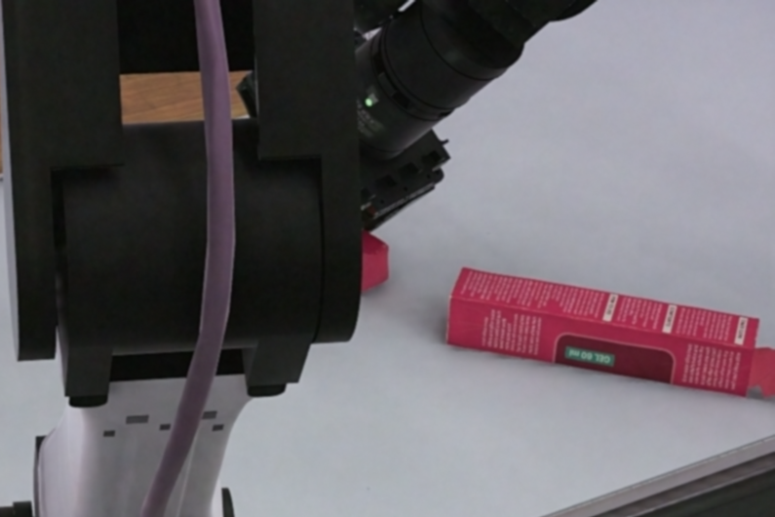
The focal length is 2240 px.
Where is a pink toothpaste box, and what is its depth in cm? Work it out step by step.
Position in the image: (559, 338)
Endpoints: (607, 373), (621, 294)
Size in the image = √((621 - 607)² + (373 - 294)²) = 80 px
Actual size ≈ 4.4 cm
Distance = focal length · actual size / size in the image = 2240 · 4.4 / 80 = 123.2 cm
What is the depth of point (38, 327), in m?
0.578
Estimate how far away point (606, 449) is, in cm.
113.6
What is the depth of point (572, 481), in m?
1.110
